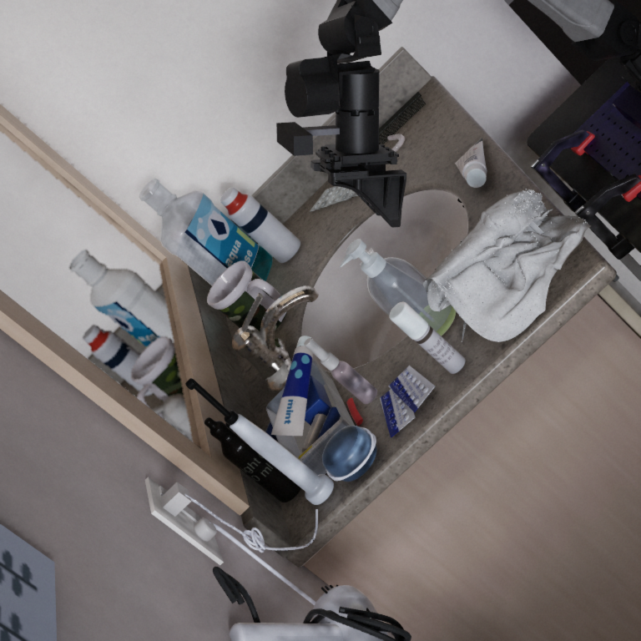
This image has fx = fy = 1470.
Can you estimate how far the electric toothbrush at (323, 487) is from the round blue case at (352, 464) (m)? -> about 0.07 metres
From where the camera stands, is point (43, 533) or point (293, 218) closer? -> point (43, 533)
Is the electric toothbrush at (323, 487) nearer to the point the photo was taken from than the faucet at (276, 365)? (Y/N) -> Y
